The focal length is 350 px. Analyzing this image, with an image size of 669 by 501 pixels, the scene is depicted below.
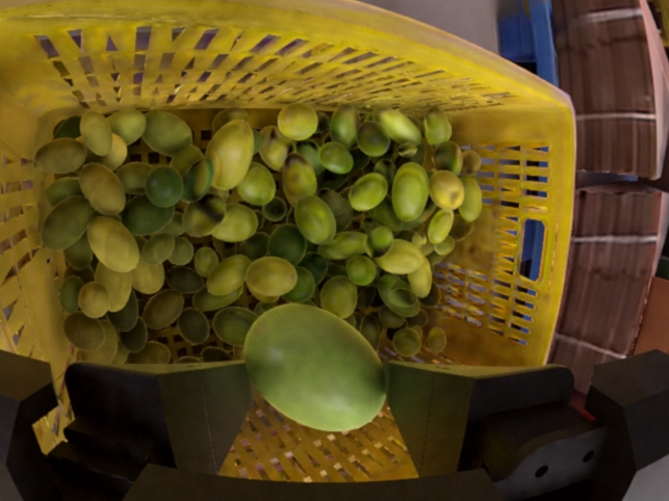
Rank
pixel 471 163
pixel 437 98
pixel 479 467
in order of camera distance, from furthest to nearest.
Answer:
pixel 471 163 > pixel 437 98 > pixel 479 467

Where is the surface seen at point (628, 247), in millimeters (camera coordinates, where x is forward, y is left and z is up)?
(476, -525, 1)

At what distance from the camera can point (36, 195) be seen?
0.208 metres

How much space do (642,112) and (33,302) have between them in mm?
818

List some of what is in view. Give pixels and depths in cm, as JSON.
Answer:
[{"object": "little olive-green fruit", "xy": [67, 232], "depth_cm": 21.0}, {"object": "green fruit", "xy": [300, 367], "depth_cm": 10.5}]

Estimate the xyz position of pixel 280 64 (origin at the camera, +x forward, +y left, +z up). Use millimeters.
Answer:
(199, 34, 117)

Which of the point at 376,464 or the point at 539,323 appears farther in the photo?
the point at 539,323

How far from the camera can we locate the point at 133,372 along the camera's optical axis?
0.213ft

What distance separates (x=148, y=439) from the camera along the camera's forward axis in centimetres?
6.4

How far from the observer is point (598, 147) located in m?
0.500

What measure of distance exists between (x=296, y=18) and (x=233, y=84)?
13.7cm

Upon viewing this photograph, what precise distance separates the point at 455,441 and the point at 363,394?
50mm

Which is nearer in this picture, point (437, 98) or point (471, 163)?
point (437, 98)

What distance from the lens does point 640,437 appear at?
0.040 m

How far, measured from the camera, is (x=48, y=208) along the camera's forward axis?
241 mm

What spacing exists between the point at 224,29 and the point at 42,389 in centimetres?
15.1

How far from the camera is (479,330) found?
1.463 feet

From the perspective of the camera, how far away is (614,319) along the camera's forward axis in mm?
508
